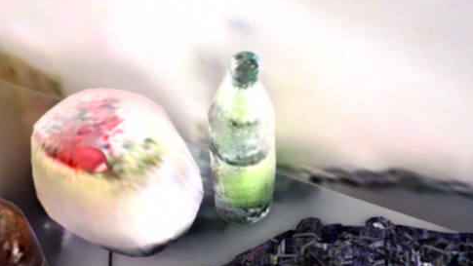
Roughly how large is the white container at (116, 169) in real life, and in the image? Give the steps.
Real size ~ 18.4 cm
Opposite edges: (64, 99), (163, 250)
Size in the image = sqrt((163 - 64)**2 + (250 - 99)**2) = 181 px
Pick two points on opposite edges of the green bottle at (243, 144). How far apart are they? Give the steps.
Real size ~ 6.6 cm
Opposite edges: (209, 146), (274, 144)
Size in the image = sqrt((274 - 209)**2 + (146 - 144)**2) = 65 px
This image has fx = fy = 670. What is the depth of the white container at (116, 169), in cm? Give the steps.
Distance from the camera = focal length * real size / size in the image = 670 * 18.4 / 181 = 68.1 cm
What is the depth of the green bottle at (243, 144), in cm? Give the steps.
Distance from the camera = focal length * real size / size in the image = 670 * 6.6 / 65 = 68.0 cm
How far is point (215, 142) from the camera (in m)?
0.66
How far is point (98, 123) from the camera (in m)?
0.64
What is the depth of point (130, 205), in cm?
62.8
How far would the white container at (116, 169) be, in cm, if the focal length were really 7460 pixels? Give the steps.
Distance from the camera = focal length * real size / size in the image = 7460 * 18.4 / 181 = 758.4 cm
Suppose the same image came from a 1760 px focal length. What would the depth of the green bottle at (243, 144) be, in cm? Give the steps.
Distance from the camera = focal length * real size / size in the image = 1760 * 6.6 / 65 = 178.7 cm
